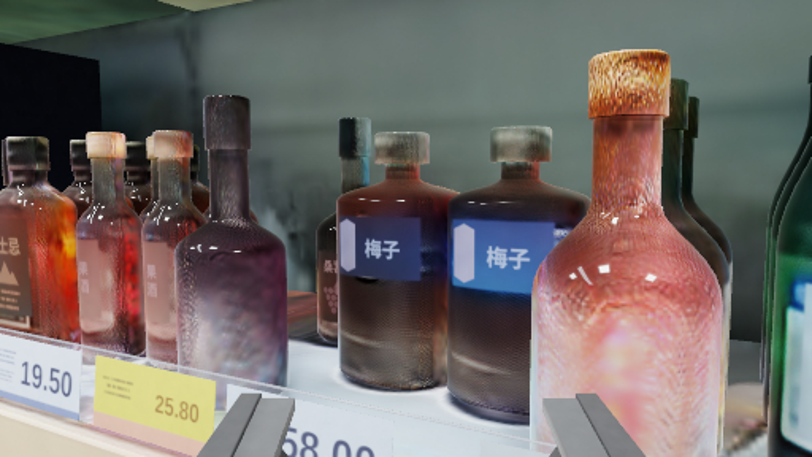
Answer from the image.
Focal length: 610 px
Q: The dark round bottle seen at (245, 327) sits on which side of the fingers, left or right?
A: Left
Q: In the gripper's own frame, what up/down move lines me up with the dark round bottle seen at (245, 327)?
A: Down 6 cm
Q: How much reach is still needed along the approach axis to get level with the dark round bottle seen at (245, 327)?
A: 21 cm
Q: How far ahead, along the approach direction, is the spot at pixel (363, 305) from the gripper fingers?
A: 25 cm
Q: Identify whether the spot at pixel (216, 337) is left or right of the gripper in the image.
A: Left
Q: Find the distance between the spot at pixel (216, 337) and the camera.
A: 36 cm
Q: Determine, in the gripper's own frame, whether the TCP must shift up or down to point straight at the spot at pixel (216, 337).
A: Down
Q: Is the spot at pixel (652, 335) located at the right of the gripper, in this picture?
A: Yep
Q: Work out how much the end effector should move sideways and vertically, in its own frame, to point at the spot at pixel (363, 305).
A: Left 3 cm / down 6 cm
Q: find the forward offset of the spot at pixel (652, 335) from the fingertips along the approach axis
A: 7 cm
